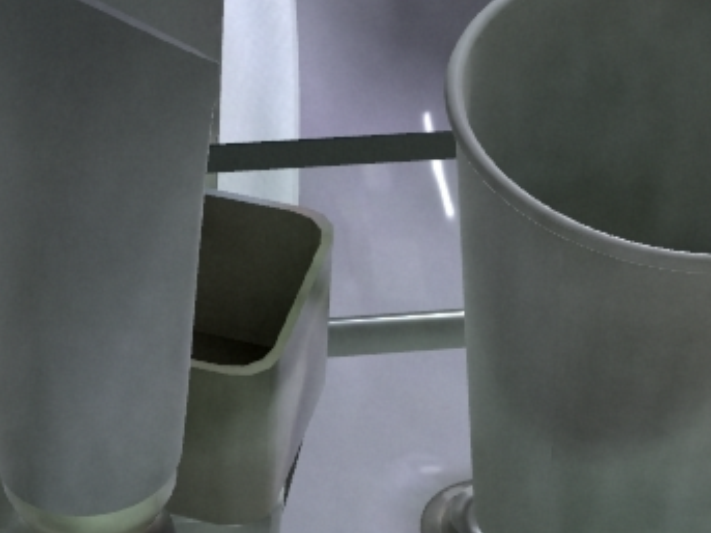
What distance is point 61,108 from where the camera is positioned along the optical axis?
367mm

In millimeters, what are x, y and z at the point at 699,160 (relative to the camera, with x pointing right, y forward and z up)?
(52, 444, 16)

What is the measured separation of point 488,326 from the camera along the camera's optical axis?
1.348 ft

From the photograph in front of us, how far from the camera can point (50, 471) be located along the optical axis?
396 mm

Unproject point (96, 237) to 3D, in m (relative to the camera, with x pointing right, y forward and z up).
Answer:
(-0.032, 0.372, 0.004)

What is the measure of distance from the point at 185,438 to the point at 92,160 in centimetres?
8.0

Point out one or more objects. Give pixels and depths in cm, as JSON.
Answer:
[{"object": "white paper cup", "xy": [608, 332], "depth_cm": 39.1}, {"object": "small white tube", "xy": [50, 73], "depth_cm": 36.6}]

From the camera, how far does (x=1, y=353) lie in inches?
15.40

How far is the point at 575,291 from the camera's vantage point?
38.9 centimetres

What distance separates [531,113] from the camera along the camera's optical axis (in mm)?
432

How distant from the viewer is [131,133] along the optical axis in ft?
1.189

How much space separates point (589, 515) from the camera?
42.0cm
